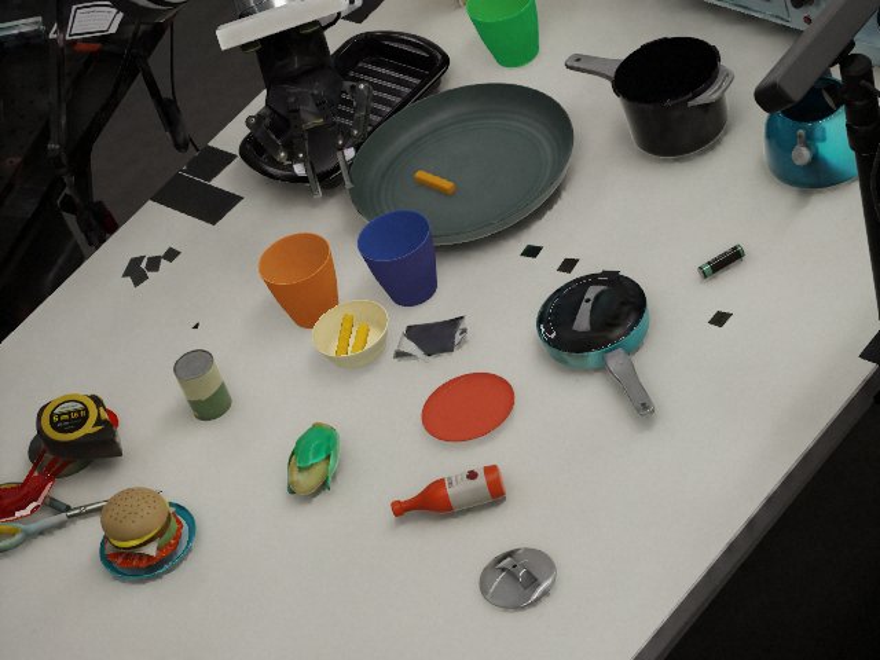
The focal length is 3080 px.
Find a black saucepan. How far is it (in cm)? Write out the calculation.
Location: (663, 91)
Edges: (644, 44), (666, 158)
Apparent size = √((666 − 644)² + (158 − 44)²) = 116 px
True size ≈ 13.0 cm
Depth = focal length × true size ÷ apparent size = 3080 × 13.0 ÷ 116 = 345.2 cm
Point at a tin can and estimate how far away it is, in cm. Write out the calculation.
Location: (206, 391)
Edges: (187, 352), (217, 417)
Apparent size = √((217 − 187)² + (417 − 352)²) = 72 px
True size ≈ 7.4 cm
Depth = focal length × true size ÷ apparent size = 3080 × 7.4 ÷ 72 = 316.6 cm
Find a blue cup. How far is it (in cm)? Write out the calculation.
Location: (407, 233)
Edges: (382, 214), (426, 300)
Apparent size = √((426 − 382)² + (300 − 214)²) = 97 px
True size ≈ 10.0 cm
Depth = focal length × true size ÷ apparent size = 3080 × 10.0 ÷ 97 = 317.5 cm
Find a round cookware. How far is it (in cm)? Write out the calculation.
Location: (583, 299)
Edges: (540, 329), (644, 295)
Apparent size = √((644 − 540)² + (329 − 295)²) = 109 px
True size ≈ 10.9 cm
Depth = focal length × true size ÷ apparent size = 3080 × 10.9 ÷ 109 = 308.0 cm
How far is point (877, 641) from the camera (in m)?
3.713
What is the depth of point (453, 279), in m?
3.216
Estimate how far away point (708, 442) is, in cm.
294.2
